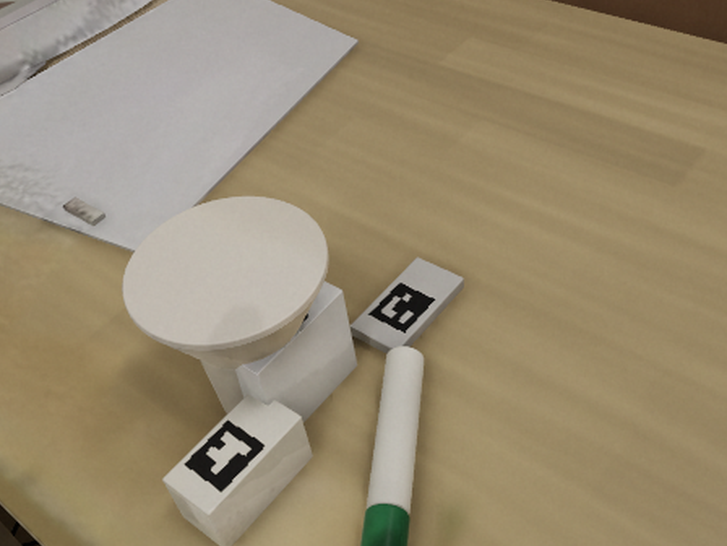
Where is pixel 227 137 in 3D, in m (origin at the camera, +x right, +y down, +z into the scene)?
(-0.096, -0.096, 0.587)

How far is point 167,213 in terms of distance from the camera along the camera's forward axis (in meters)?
0.535

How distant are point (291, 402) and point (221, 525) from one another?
6.7 cm

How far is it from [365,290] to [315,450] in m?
0.108

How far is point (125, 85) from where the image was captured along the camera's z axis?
2.147ft

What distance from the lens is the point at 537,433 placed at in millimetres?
392

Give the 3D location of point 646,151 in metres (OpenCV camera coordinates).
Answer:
(0.177, -0.076, 0.526)

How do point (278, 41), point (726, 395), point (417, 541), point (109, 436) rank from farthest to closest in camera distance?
point (278, 41)
point (109, 436)
point (726, 395)
point (417, 541)

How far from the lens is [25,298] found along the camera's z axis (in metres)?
0.500

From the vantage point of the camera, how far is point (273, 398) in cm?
37.9

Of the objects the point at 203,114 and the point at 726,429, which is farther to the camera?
the point at 203,114

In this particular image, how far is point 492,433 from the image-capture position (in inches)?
15.54

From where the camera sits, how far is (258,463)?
0.359m

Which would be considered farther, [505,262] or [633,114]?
[633,114]

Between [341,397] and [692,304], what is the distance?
0.189 m

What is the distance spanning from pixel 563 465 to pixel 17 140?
1.523 ft

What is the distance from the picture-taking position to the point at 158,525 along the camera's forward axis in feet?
1.248

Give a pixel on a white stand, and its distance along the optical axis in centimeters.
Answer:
[273,366], 36.9 centimeters
